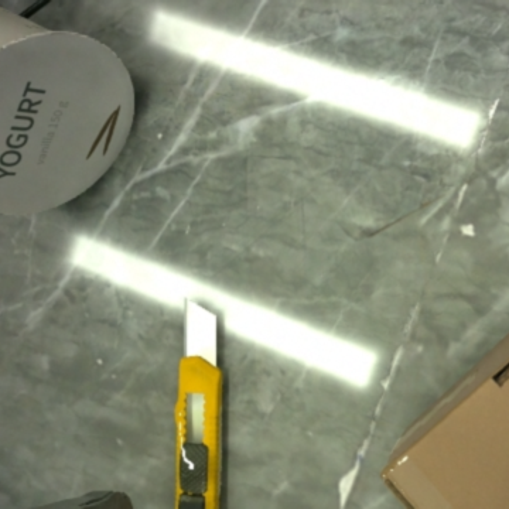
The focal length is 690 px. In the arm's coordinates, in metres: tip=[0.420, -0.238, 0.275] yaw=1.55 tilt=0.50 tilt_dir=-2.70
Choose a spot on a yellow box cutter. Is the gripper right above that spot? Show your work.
Yellow box cutter: at (200, 431)
Going straight down, the gripper lands at: (468, 290)
Error right in the image ≈ -0.133 m
Error up in the image ≈ -0.075 m
Image right, in the arm's axes = (cos(yaw), sin(yaw)) = (cos(1.55), sin(1.55)) = (0.021, 1.000)
Image up, in the arm's axes = (-sin(yaw), cos(yaw)) = (-1.000, 0.021)
Move = error right × image right + error up × image up = -0.133 × (0.021, 1.000) + (-0.075) × (-1.000, 0.021) = (0.072, -0.135) m
Goal = tip + move = (0.420, -0.238) + (0.072, -0.135) = (0.492, -0.373) m
Distance to move = √(0.072² + (-0.135)²) = 0.153 m
Lined up (within 0.02 m)? 0.153 ≥ 0.02, so no
